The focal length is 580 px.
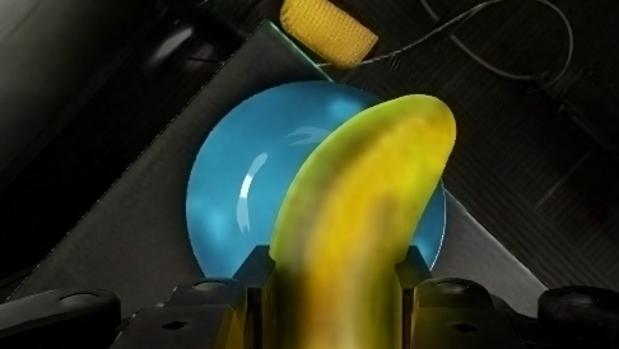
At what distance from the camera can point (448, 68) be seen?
0.955 metres

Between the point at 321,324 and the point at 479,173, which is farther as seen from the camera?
the point at 479,173

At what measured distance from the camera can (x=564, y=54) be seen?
94.2cm

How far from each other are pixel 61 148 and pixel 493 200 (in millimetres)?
729

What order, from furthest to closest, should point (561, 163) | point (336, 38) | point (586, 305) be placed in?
point (561, 163)
point (336, 38)
point (586, 305)

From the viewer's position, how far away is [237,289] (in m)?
0.093

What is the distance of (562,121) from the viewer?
0.955 m

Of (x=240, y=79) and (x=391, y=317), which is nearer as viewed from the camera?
(x=391, y=317)

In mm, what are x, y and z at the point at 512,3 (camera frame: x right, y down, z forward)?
(336, -284, 938)

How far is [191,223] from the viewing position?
8.92 inches

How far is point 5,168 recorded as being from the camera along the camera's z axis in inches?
37.61

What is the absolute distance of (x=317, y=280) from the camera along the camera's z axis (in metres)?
0.114

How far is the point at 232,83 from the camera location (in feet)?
0.753

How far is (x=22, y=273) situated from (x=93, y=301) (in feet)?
3.081

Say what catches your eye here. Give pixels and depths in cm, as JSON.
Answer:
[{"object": "yellow banana", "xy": [322, 319], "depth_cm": 11.4}, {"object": "yellow block", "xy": [349, 35], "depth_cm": 88.9}]

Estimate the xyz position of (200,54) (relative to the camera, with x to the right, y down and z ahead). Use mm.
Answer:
(-179, -199, 974)

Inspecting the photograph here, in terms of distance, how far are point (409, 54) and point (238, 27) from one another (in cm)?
28.5

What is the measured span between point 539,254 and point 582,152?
18.8 cm
